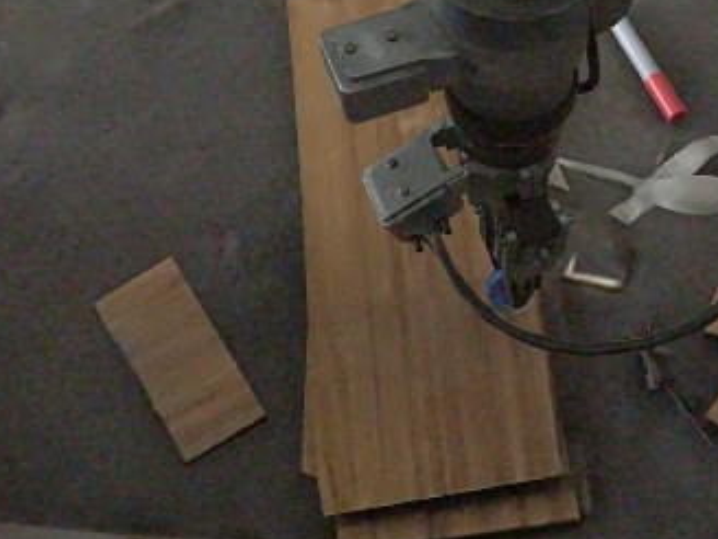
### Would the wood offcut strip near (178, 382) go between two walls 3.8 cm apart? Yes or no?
No

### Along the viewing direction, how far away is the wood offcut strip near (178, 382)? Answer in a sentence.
It's roughly 81.8 cm from the lens.

